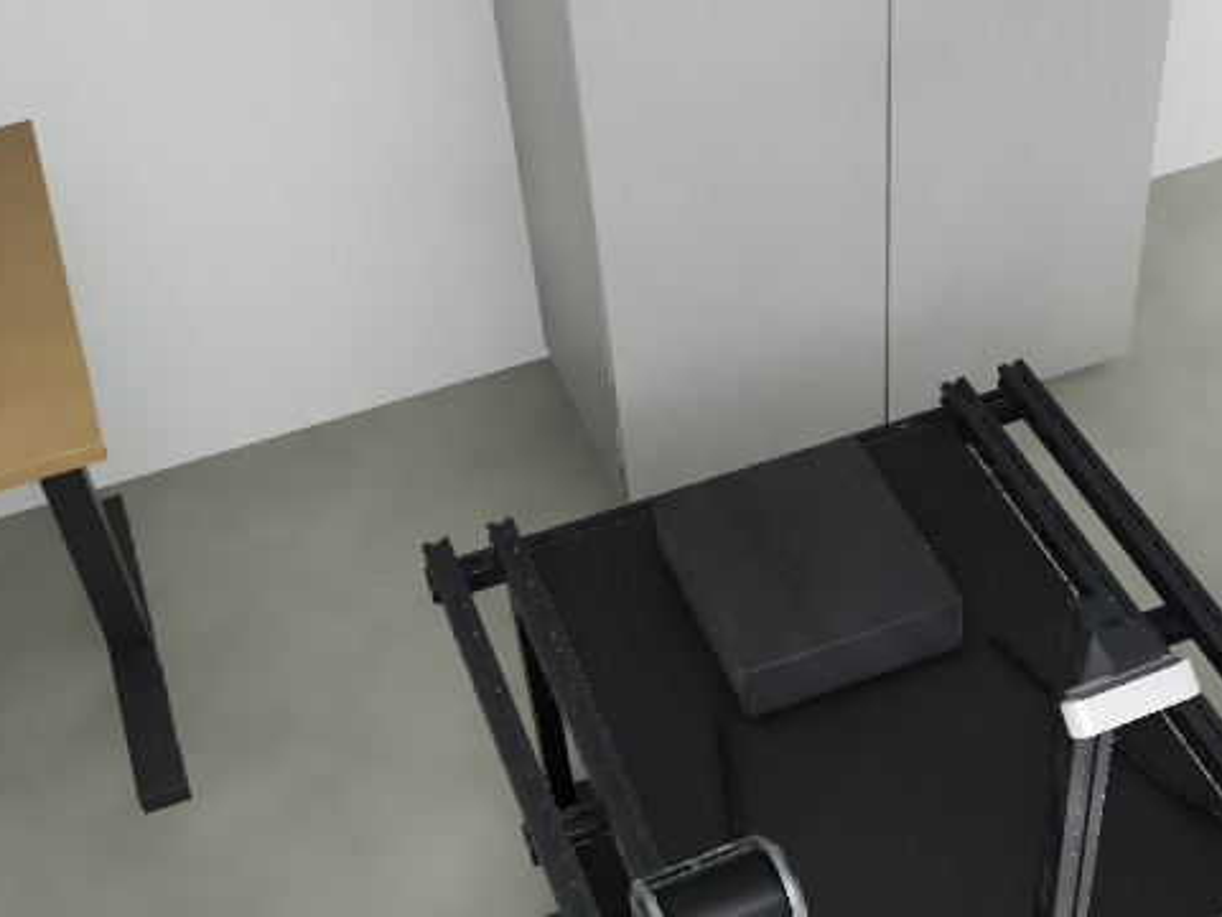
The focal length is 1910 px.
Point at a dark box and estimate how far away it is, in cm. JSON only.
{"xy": [793, 564], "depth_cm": 191.4}
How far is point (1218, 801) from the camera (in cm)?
175.3
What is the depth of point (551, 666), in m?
1.905
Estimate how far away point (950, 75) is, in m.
2.713
